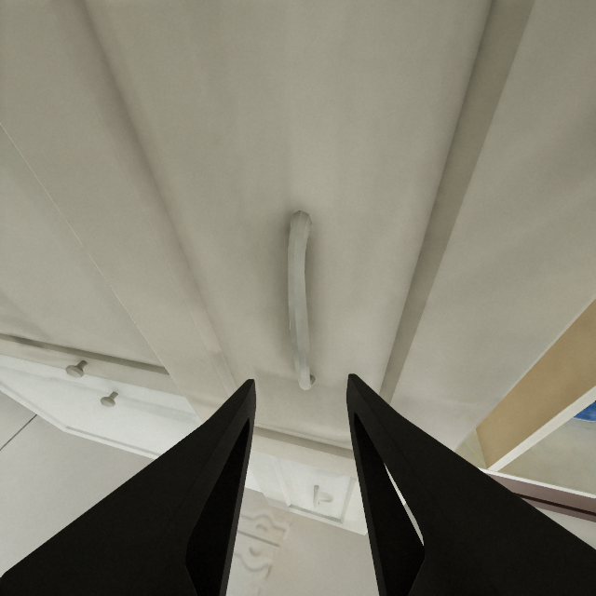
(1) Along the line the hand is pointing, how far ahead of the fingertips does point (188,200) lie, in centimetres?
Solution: Around 1.8 centimetres
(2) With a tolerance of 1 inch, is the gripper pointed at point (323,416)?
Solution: Nope
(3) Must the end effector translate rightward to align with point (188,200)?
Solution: Nope
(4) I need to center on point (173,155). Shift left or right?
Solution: Left
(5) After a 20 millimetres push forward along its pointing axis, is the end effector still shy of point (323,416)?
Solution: Yep
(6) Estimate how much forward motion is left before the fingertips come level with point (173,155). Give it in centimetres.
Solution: Around 1.4 centimetres
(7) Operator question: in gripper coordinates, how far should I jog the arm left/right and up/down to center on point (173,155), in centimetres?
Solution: Left by 4.3 centimetres, then up by 8.9 centimetres
